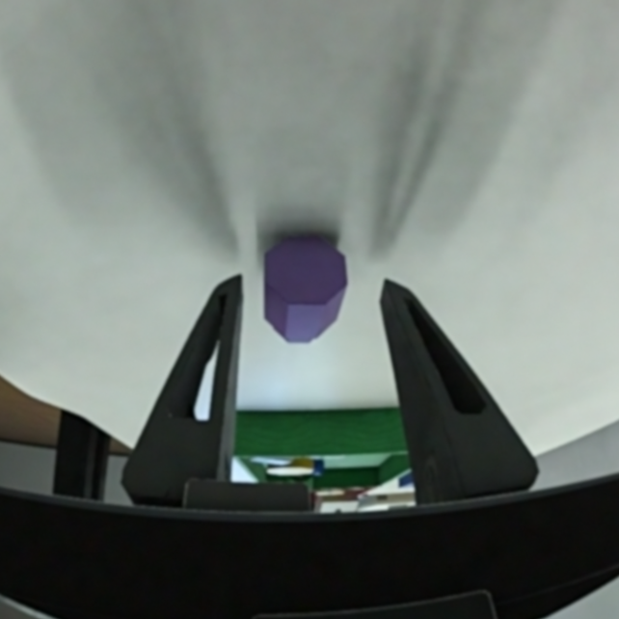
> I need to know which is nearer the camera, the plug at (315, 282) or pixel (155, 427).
Pixel (155, 427)
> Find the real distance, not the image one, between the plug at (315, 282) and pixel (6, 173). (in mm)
91 millimeters
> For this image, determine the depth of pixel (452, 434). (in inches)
3.0 inches
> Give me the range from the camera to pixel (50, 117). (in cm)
8.0 centimeters
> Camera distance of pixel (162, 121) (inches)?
3.4 inches
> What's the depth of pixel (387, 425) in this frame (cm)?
27.7 centimeters
